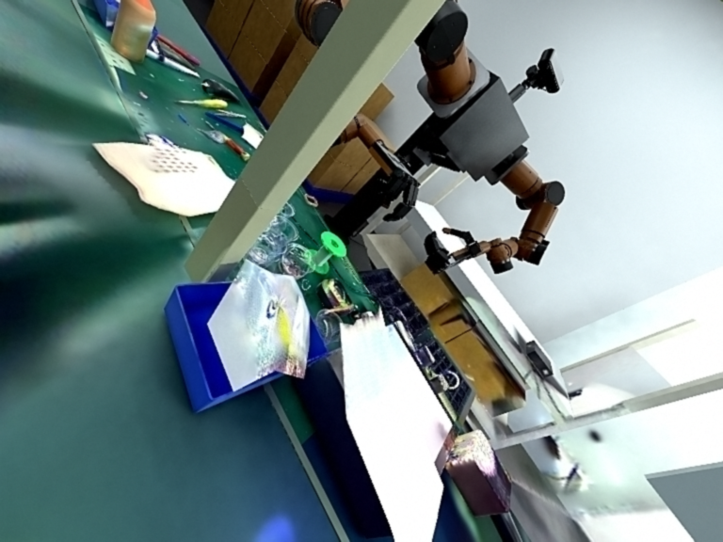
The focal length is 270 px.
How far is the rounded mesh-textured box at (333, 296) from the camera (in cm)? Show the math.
Real span ≈ 9.4 cm
Opposite edges: (324, 280), (344, 315)
Span in the image = √((344 − 324)² + (315 − 280)²) = 40 px
Distance from the camera = focal length × real span / span in the image = 270 × 9.4 / 40 = 63.5 cm
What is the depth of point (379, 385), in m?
0.390
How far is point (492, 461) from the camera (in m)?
0.589
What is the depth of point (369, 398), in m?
0.361
